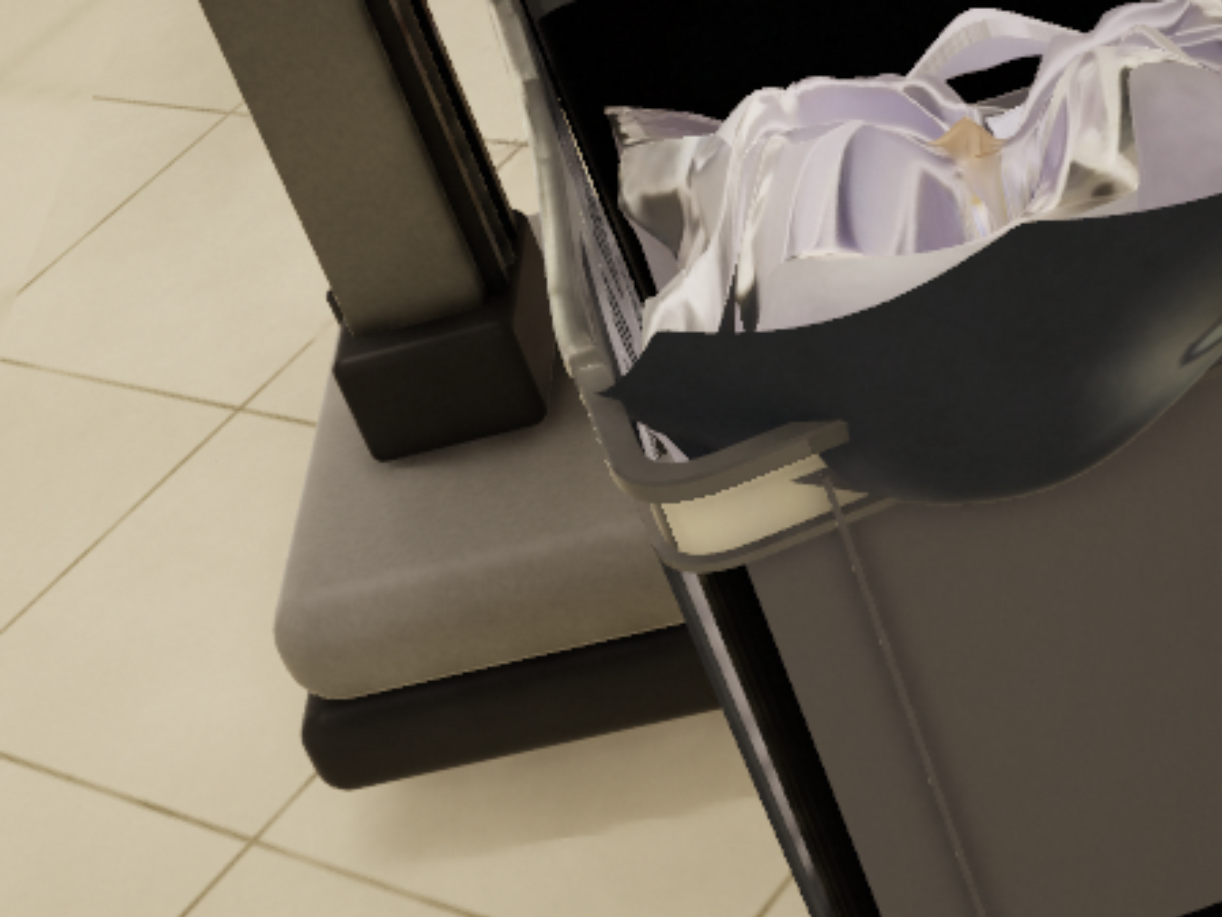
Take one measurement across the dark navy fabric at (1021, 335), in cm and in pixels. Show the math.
Actual size ≈ 9.4 cm
Opposite edges: (990, 245), (1070, 478)
Size in the image = √((1070 − 990)² + (478 − 245)²) = 246 px
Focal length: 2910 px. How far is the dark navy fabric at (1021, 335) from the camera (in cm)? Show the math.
Depth = focal length × actual size / size in the image = 2910 × 9.4 / 246 = 111.2 cm
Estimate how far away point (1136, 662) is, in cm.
116.1
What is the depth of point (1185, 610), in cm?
115.1
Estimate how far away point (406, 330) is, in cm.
196.3
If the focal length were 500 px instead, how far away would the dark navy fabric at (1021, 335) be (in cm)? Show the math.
Depth = focal length × actual size / size in the image = 500 × 9.4 / 246 = 19.1 cm
